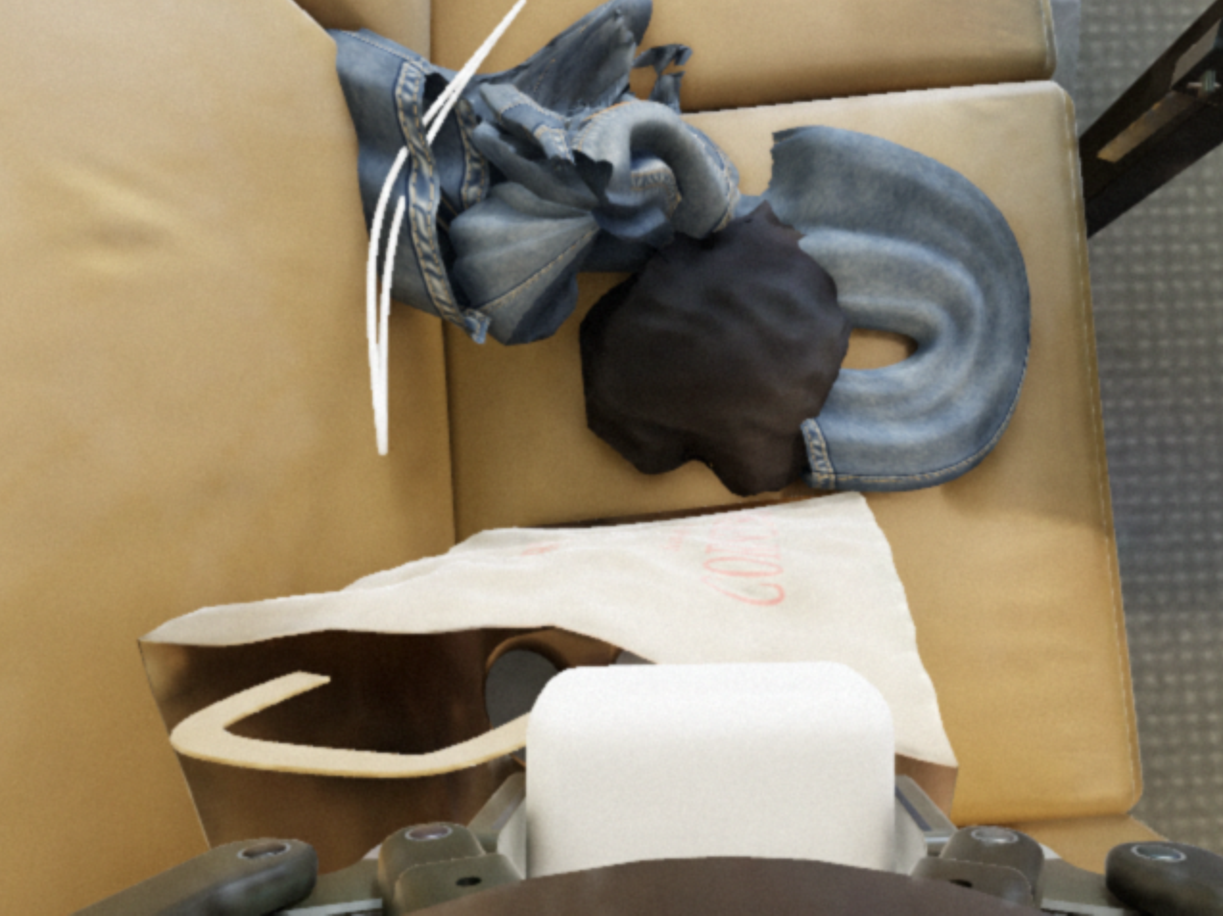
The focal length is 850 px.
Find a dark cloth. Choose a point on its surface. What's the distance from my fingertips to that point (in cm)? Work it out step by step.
Where the fingertips would meet: at (710, 826), depth ≈ 15.7 cm
Dark cloth: at (755, 363), depth ≈ 56.4 cm
Forward = object depth - fingertip depth = 56.4 - 15.7 = 40.7 cm
Right of the fingertips ≈ 3.2 cm
Down from the fingertips ≈ -12.9 cm
Total distance = √(forward² + right² + down²) = √(40.7² + 3.2² + (-12.9)²) = 42.8 cm
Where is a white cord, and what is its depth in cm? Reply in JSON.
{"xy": [381, 394], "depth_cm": 41.1}
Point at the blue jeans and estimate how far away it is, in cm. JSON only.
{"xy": [567, 150], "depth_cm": 51.9}
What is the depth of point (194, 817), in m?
0.361
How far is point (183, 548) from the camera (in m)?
0.365
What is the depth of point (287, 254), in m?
0.437
